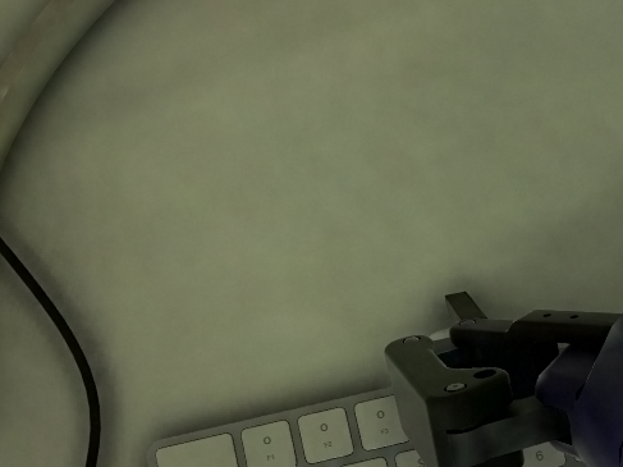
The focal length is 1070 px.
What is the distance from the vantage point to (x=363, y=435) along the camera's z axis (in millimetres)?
348

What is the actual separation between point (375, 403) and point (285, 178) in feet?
0.29

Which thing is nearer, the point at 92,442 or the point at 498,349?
the point at 498,349

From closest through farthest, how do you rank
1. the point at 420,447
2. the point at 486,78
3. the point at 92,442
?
the point at 420,447, the point at 92,442, the point at 486,78

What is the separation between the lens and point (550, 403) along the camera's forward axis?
26.1cm

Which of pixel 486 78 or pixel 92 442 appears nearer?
pixel 92 442

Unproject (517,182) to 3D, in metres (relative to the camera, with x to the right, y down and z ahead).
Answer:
(0.073, -0.018, 0.376)

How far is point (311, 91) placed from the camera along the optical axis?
15.33 inches

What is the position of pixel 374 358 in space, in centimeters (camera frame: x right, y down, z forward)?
(2.1, 4.3, 36.4)

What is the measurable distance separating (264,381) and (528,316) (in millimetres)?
107

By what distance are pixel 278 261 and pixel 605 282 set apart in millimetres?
114

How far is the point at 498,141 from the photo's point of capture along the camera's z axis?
1.246 feet

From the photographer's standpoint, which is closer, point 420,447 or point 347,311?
point 420,447

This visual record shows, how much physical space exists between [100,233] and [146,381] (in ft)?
0.18

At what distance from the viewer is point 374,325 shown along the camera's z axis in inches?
14.44

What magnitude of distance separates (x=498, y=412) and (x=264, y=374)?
0.12 meters

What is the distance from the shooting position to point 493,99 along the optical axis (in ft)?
1.26

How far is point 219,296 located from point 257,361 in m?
0.03

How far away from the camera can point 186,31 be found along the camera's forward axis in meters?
0.40

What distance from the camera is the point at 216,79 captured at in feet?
1.29

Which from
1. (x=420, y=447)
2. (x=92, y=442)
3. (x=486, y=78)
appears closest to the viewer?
(x=420, y=447)

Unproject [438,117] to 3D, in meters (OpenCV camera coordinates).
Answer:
(0.045, -0.042, 0.384)

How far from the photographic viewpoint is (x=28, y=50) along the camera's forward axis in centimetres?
37.9
